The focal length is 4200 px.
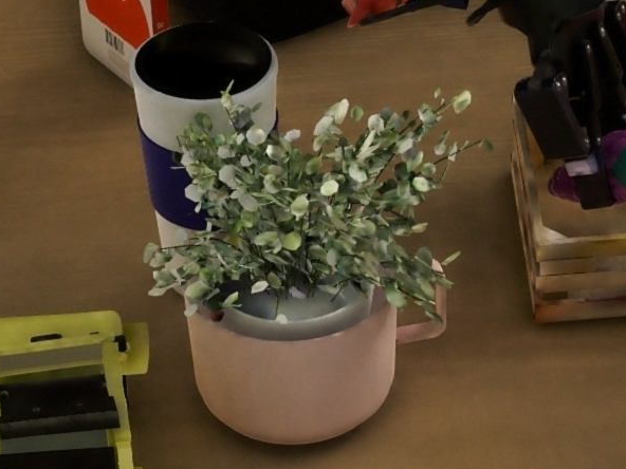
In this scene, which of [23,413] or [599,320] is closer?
[23,413]

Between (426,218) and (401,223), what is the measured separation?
190 mm

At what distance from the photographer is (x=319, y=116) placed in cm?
275.3

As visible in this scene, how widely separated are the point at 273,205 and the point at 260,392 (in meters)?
0.12

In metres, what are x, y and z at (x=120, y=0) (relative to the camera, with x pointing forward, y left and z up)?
(2.752, 0.126, 0.153)

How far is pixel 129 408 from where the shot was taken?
2522 mm

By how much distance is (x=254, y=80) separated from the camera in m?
2.50

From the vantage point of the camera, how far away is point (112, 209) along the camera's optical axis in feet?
8.80

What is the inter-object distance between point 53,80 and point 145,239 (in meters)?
0.19

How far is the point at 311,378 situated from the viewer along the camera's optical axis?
2443 millimetres

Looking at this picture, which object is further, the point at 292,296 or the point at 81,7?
the point at 81,7

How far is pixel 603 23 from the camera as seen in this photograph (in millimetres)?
2598

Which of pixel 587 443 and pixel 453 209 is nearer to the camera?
pixel 587 443

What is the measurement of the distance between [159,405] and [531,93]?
29.1 centimetres

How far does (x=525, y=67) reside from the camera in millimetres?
2788

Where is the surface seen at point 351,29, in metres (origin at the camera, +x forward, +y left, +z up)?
(2.832, -0.026, 0.139)

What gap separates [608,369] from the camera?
253.2 cm
